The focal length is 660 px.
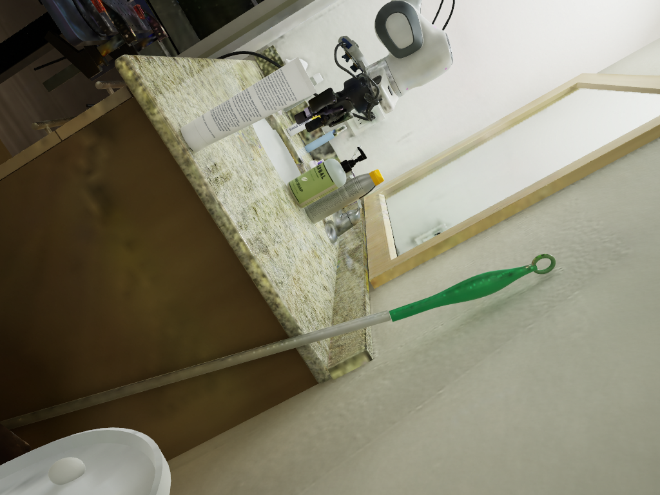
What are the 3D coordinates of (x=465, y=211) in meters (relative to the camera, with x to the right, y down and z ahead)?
(0.291, -0.077, 1.416)

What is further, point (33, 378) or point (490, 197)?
point (490, 197)

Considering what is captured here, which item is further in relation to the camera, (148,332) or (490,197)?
(490,197)

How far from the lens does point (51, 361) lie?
1.055 m

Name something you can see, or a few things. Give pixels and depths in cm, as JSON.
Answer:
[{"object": "faucet", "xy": [345, 225], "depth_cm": 169.1}, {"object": "green soap bottle", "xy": [325, 171], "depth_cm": 145.2}]

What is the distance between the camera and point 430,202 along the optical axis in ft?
5.447

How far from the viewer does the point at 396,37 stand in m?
1.312

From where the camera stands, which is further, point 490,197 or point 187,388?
point 490,197

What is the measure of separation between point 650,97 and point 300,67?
2.917ft

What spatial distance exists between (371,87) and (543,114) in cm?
75.0

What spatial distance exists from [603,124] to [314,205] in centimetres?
66.3

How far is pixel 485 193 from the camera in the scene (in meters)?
1.457

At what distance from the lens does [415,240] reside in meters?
1.423

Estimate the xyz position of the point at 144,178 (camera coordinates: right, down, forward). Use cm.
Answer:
(-27.3, -10.2, 96.9)

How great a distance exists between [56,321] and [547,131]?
4.022 feet

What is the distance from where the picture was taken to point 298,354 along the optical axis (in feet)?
3.400

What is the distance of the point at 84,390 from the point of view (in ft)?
3.501

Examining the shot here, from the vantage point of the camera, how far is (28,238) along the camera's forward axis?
1.001m
